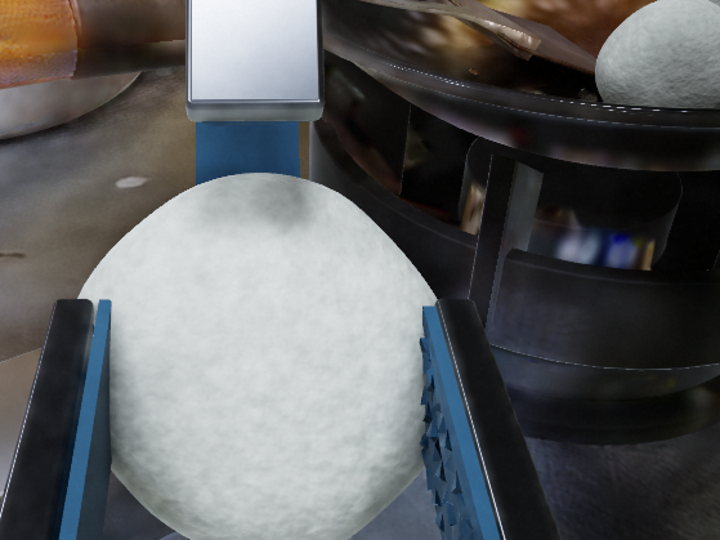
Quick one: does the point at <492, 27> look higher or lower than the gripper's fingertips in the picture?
The point at <492, 27> is higher in the picture.
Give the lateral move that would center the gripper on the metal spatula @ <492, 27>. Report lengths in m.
Something like 0.113 metres right.
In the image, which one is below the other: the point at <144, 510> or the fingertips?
The point at <144, 510> appears below the fingertips in the image.
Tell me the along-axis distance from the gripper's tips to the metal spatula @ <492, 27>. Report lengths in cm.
Still 30.6 centimetres.
